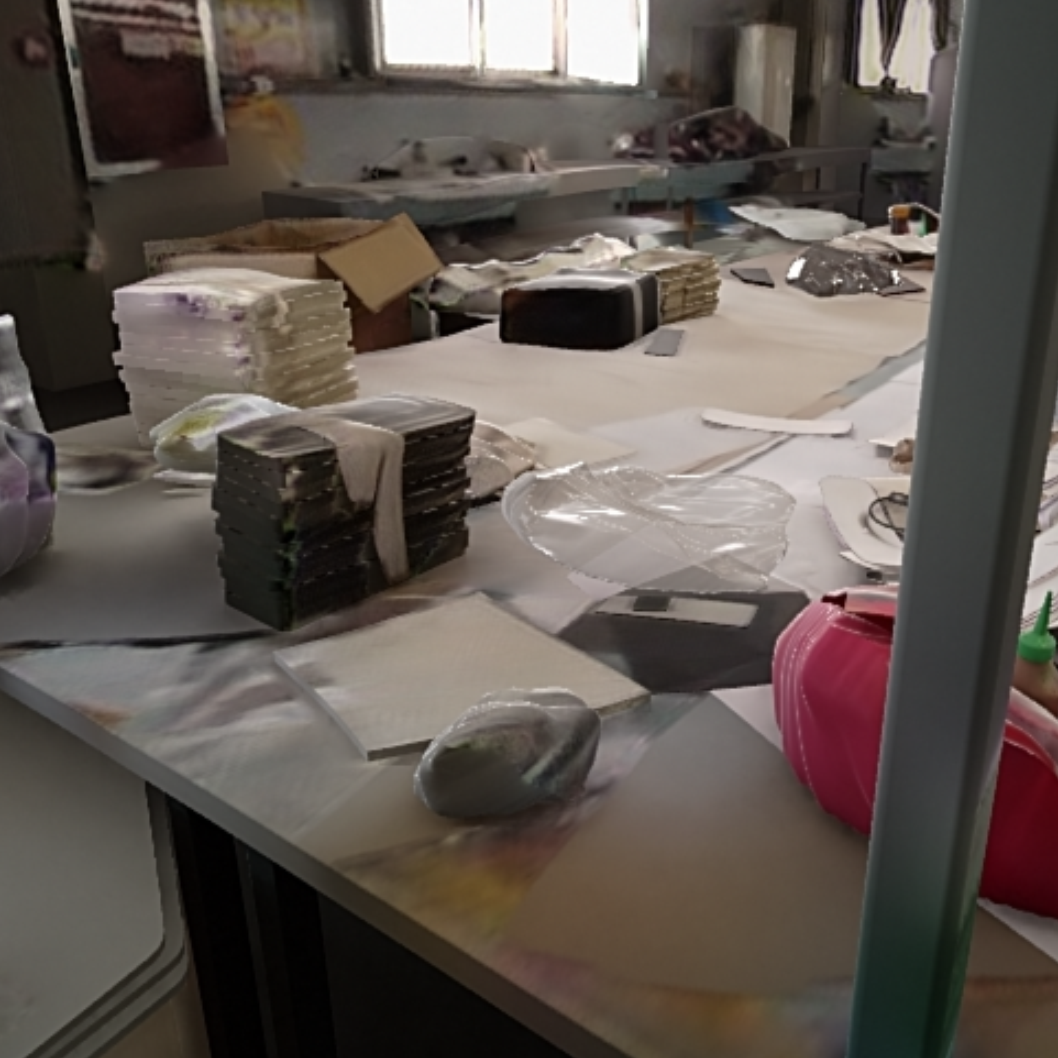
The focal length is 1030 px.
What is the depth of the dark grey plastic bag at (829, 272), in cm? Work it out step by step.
Physical size ~ 31.1 cm
Edge pixels: (789, 264), (897, 287)
Apparent size = sqrt((897 - 789)**2 + (287 - 264)**2) = 110 px
Distance = focal length * physical size / apparent size = 1030 * 31.1 / 110 = 291.2 cm
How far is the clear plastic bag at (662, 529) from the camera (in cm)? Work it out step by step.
Physical size ~ 33.1 cm
Edge pixels: (506, 517), (787, 539)
Apparent size = sqrt((787 - 506)**2 + (539 - 517)**2) = 282 px
Distance = focal length * physical size / apparent size = 1030 * 33.1 / 282 = 120.9 cm
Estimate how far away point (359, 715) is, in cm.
88.9
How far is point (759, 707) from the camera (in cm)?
92.8
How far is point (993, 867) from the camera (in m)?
0.691
